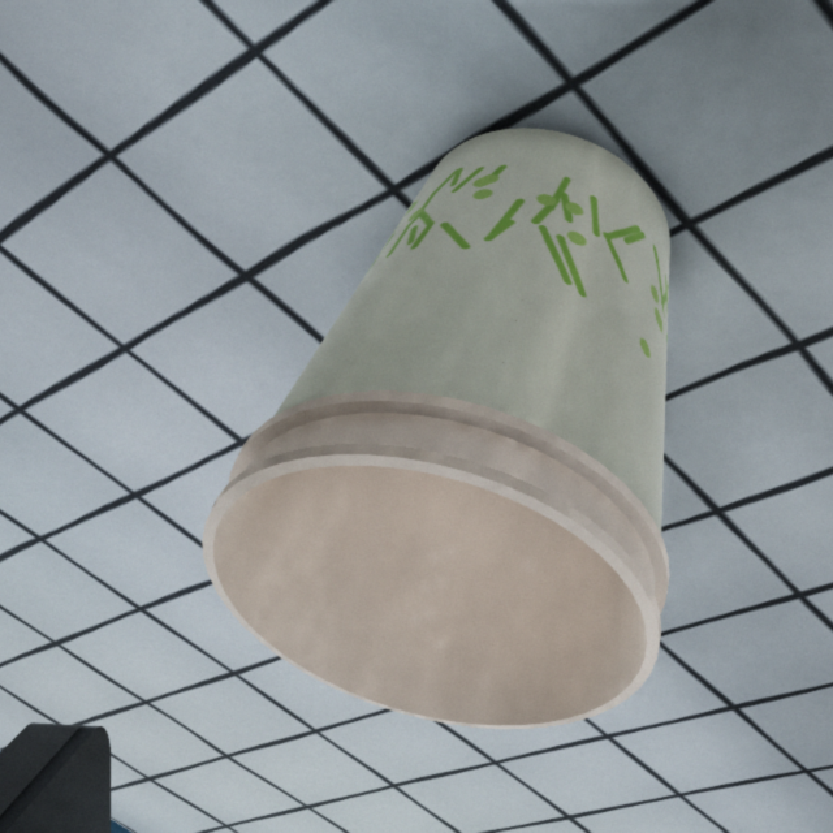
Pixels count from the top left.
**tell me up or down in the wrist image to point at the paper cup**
Up

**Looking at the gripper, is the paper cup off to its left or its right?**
Left

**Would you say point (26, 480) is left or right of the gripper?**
Left

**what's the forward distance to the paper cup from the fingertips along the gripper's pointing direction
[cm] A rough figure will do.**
7 cm

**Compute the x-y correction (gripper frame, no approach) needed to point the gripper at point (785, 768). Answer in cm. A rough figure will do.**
Right by 7 cm, down by 11 cm

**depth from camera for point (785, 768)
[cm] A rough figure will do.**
43 cm

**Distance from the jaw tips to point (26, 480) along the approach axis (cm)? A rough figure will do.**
24 cm

